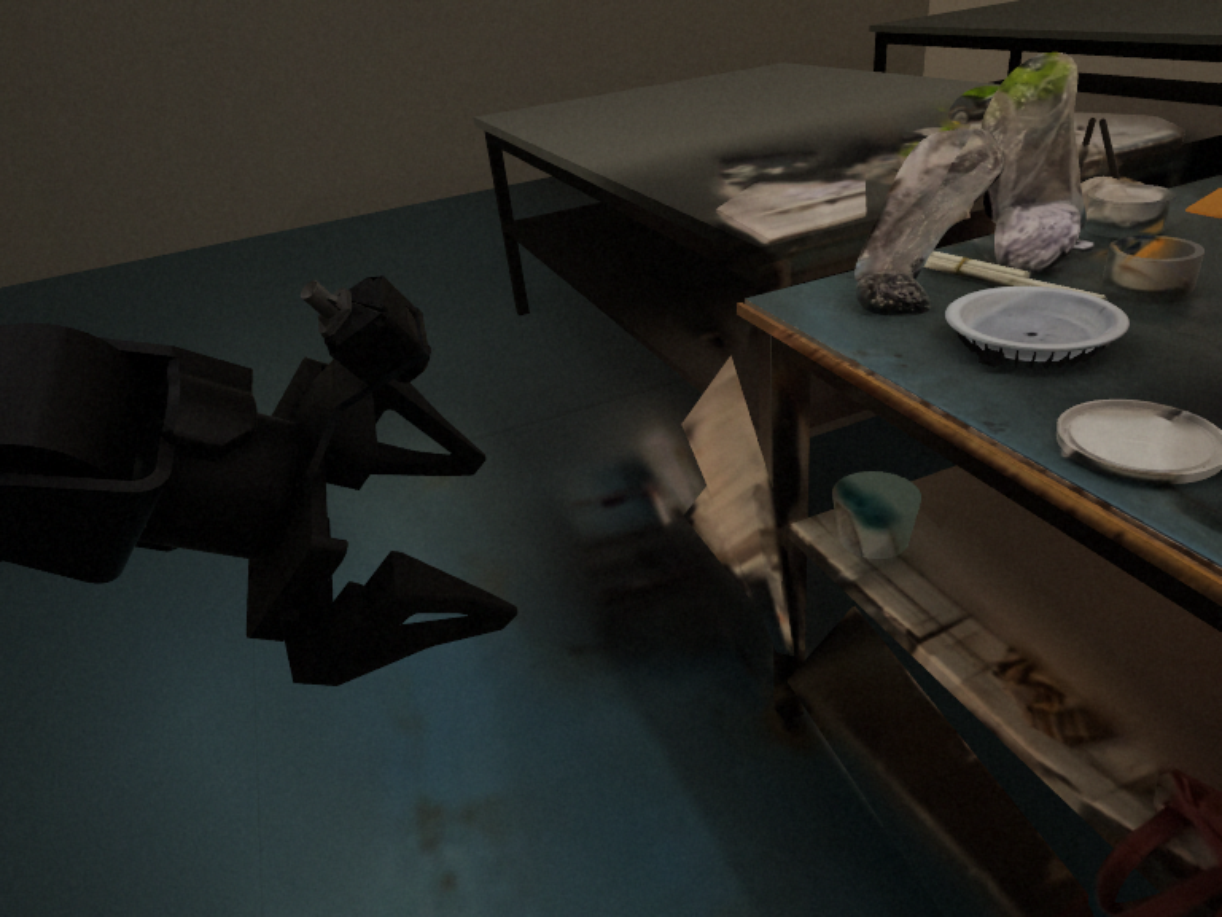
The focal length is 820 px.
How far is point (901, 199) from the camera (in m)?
0.927
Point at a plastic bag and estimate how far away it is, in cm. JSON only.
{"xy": [1031, 210], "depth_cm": 98.6}
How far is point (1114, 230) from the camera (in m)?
1.061
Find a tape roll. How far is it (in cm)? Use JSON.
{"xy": [1141, 263], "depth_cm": 88.3}
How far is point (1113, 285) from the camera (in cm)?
91.9
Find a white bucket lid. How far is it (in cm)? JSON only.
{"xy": [1116, 429], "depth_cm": 67.4}
